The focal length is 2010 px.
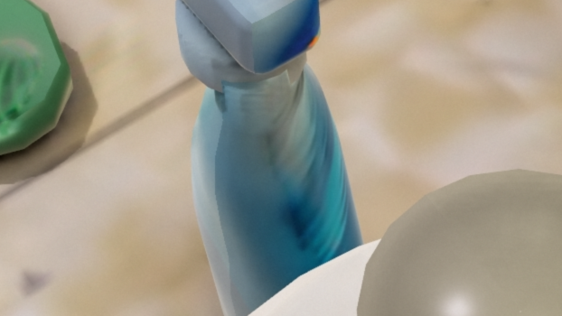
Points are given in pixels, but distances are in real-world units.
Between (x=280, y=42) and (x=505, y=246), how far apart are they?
0.228 m

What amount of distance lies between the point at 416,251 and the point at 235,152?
0.267 meters

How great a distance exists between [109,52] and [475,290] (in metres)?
0.505

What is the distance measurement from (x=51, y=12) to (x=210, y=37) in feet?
0.895

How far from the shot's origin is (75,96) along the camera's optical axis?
780mm

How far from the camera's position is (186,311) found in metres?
0.730

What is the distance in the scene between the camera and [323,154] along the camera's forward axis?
22.60 inches

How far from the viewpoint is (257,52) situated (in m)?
0.521

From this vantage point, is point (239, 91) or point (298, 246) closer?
point (239, 91)

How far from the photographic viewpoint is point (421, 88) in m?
0.770

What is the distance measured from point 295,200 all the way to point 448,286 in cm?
27.8

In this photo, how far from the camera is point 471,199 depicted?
304 mm

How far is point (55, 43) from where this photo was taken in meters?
0.769

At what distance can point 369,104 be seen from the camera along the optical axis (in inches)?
30.26

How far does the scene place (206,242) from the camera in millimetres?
654

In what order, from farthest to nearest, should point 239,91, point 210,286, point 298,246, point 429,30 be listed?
point 429,30 → point 210,286 → point 298,246 → point 239,91

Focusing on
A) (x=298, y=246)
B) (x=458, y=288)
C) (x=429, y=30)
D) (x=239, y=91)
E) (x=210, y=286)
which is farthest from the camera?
(x=429, y=30)

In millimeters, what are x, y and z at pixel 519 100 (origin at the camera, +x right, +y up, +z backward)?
(90, 22, -765)

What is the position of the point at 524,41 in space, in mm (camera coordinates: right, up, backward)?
(94, 45, -778)

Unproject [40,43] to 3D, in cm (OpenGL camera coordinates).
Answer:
(-9.2, 4.4, -76.8)

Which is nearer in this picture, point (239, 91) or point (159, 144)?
point (239, 91)

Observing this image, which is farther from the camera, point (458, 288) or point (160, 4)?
point (160, 4)

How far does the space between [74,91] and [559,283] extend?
19.75 inches
